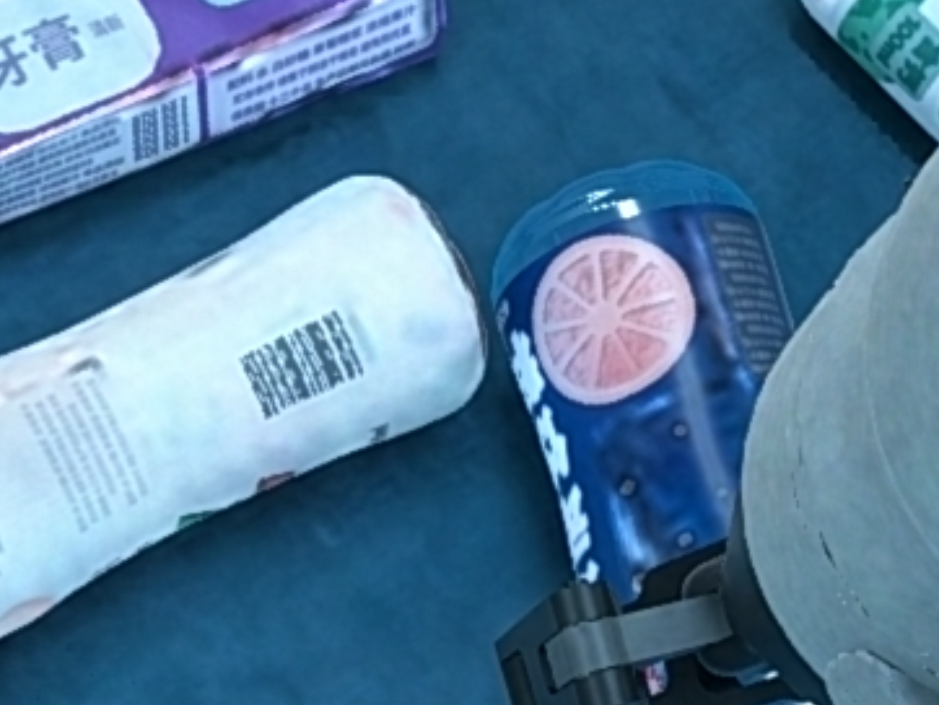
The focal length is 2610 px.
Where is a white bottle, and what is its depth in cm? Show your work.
Location: (351, 320)
Opposite edges: (27, 347), (130, 554)
Span in pixels = sqrt((130 - 27)^2 + (554 - 347)^2) = 231 px
True span ≈ 5.6 cm
Distance = focal length * true span / span in pixels = 2610 * 5.6 / 231 = 63.3 cm
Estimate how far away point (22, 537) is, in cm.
61.6
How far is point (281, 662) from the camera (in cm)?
66.2
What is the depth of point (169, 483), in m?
0.63
